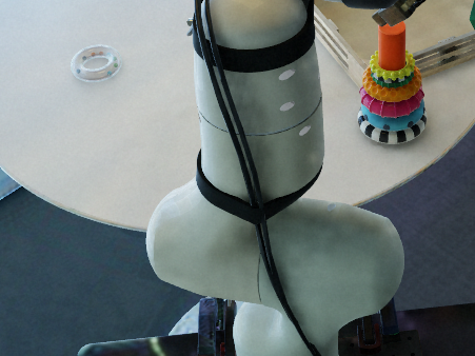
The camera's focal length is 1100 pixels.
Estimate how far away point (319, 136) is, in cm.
97.2
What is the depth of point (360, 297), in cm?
102.8
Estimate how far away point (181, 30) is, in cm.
189.1
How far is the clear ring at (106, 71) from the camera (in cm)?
179.0
